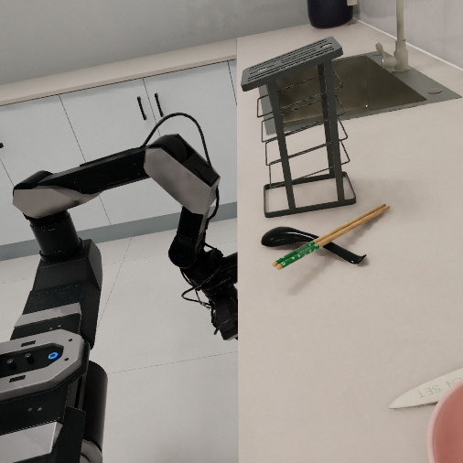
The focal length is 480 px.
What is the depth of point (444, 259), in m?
0.564
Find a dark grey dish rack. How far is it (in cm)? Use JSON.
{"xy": [333, 132], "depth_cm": 66.0}
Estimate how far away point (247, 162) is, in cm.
94.7
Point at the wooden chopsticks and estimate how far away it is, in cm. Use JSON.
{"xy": [302, 251], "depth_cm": 57.5}
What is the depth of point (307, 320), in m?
0.514
